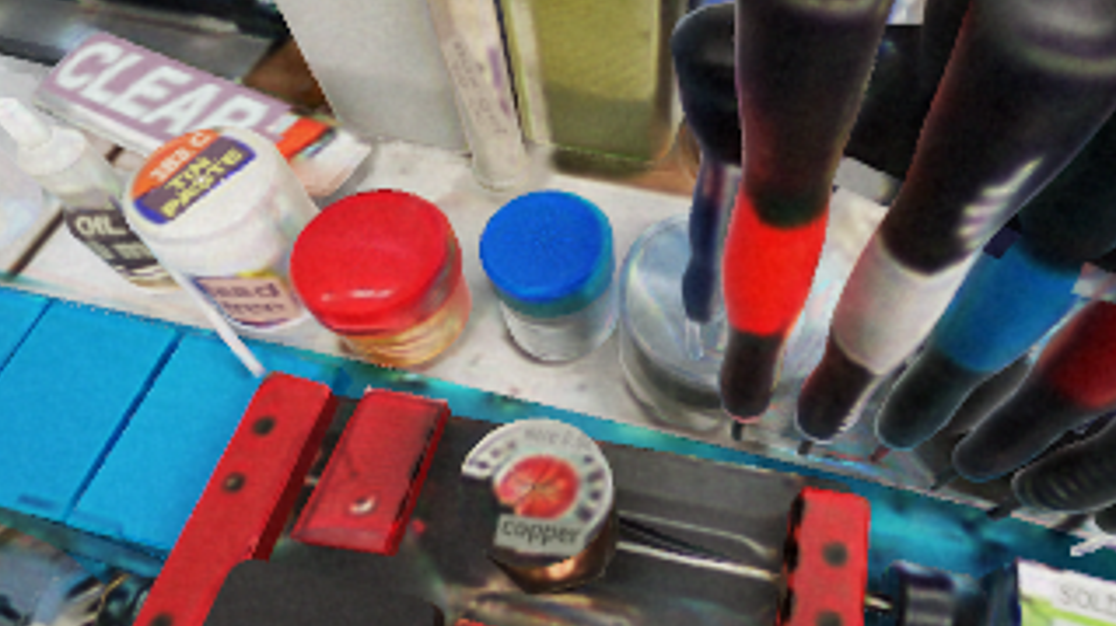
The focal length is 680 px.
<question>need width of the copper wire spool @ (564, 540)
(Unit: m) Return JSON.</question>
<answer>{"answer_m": 0.028}</answer>
